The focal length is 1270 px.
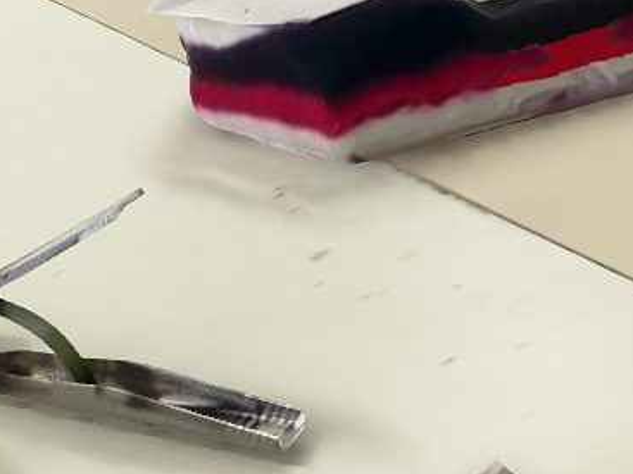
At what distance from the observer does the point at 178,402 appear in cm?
44.6

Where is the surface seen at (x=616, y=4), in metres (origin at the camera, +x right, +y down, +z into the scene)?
(0.130, -0.101, 0.556)

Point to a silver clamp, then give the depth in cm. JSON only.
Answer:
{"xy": [223, 411], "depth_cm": 43.5}

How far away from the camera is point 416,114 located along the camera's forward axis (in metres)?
0.57

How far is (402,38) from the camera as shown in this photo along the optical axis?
1.814 feet

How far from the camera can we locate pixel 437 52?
1.823 ft

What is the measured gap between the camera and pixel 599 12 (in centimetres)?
55.7

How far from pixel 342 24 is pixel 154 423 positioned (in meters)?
0.20

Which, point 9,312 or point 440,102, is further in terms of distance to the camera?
point 440,102

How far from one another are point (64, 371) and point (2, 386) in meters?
0.02

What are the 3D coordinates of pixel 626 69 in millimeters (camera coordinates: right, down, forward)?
(137, -74, 565)

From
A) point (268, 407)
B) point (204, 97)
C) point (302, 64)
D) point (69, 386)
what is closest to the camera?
point (268, 407)

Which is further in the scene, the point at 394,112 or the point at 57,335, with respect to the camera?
the point at 394,112

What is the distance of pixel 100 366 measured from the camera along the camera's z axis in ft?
1.51

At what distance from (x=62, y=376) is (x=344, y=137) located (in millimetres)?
173

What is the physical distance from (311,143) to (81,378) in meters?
0.18

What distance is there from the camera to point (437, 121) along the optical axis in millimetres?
568

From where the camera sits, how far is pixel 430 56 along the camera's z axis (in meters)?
0.56
